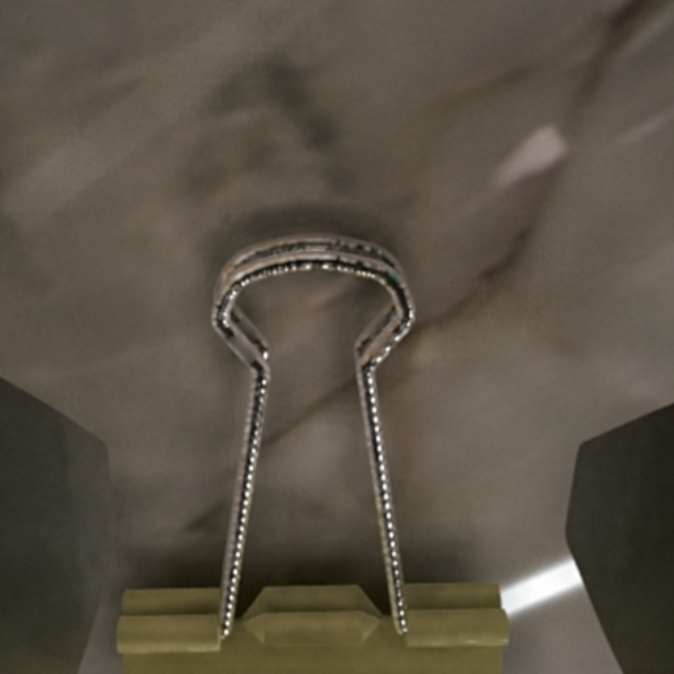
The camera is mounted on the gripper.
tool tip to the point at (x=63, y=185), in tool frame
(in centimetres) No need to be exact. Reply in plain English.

Looks like 3 cm to the left, 3 cm up and 1 cm forward.

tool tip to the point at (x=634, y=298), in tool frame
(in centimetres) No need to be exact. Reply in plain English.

Looks like 3 cm to the right, 1 cm up and 1 cm forward.

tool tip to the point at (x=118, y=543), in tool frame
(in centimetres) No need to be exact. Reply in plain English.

Looks like 3 cm to the left, 2 cm down and 2 cm forward.

